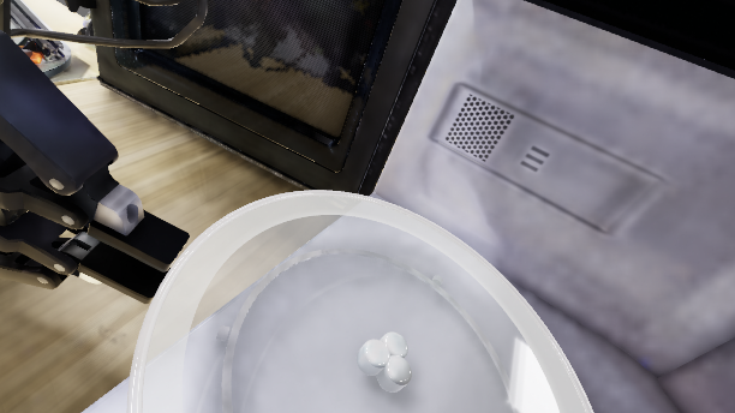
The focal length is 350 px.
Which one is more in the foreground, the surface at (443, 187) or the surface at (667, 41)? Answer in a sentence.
The surface at (667, 41) is nearer.
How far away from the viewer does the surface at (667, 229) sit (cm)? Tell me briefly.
Looks like 24 cm.
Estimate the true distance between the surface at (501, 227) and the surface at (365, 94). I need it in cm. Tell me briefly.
About 15 cm.
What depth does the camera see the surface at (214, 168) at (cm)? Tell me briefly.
35 cm or so.
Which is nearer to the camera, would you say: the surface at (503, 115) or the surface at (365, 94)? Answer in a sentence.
The surface at (503, 115) is the nearer one.
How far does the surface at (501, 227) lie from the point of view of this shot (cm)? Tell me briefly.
29 cm, roughly.
